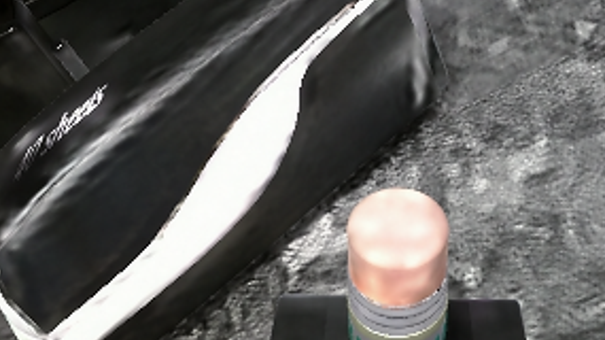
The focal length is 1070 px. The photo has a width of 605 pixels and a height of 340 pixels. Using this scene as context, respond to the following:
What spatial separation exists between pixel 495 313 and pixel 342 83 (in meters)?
0.247

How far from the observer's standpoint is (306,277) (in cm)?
33.0

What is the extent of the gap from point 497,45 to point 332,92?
7.0 centimetres

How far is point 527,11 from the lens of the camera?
0.372m

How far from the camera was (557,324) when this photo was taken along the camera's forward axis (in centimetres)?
27.6

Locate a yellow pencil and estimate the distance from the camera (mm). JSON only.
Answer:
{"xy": [410, 304], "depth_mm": 72}

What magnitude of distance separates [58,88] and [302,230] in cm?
10.8

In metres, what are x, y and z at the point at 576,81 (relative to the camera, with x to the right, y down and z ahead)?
(0.087, -0.028, 0.337)

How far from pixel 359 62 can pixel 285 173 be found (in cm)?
4.1

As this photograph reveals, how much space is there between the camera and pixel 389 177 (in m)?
0.345

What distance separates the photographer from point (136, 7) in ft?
1.531

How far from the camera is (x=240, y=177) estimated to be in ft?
1.065

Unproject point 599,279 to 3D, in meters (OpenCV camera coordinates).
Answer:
(0.080, 0.029, 0.280)

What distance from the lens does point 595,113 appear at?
1.060 feet

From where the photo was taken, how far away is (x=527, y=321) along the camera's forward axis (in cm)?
28.1
